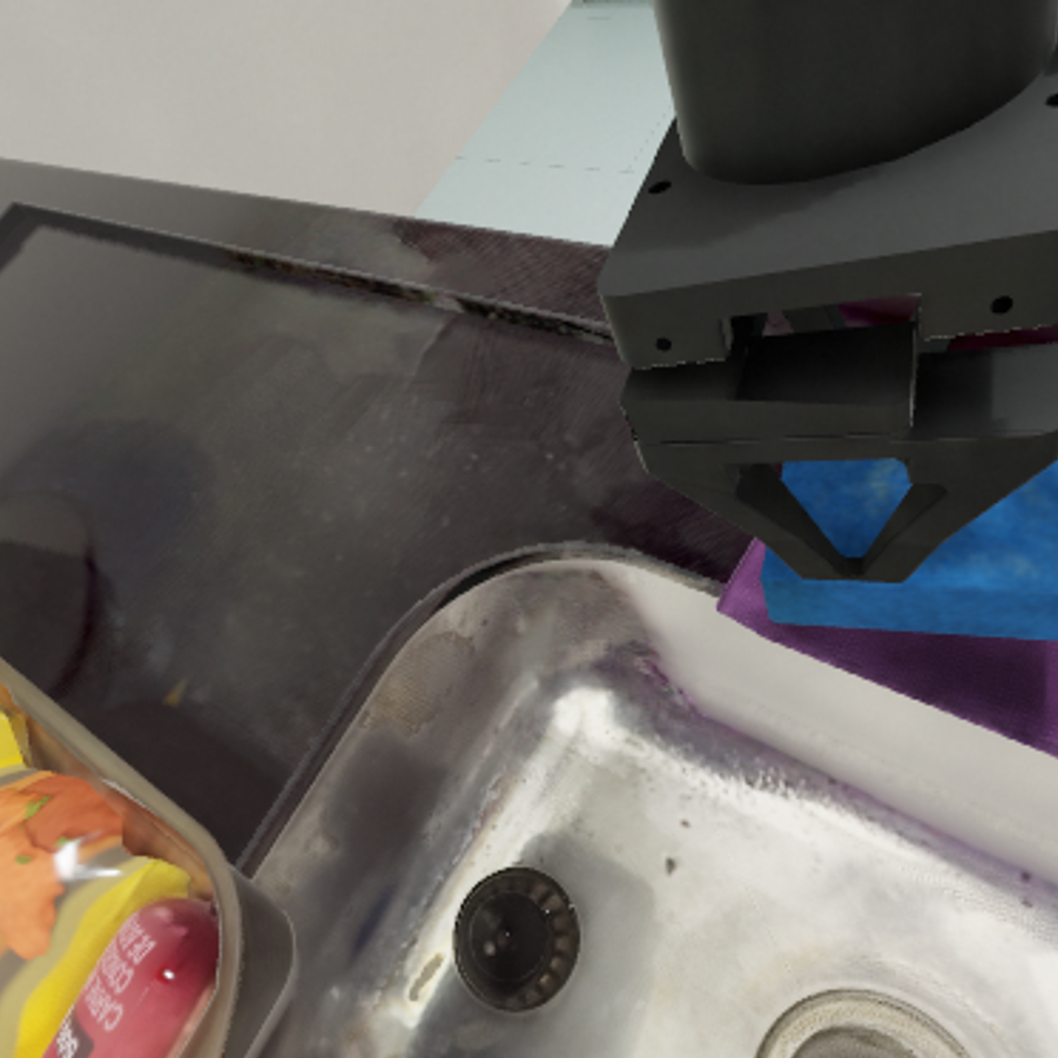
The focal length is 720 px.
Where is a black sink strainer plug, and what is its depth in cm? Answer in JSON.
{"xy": [516, 965], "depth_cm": 42.2}
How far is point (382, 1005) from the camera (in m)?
0.44
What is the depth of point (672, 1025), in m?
0.40
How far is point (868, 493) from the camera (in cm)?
18.0
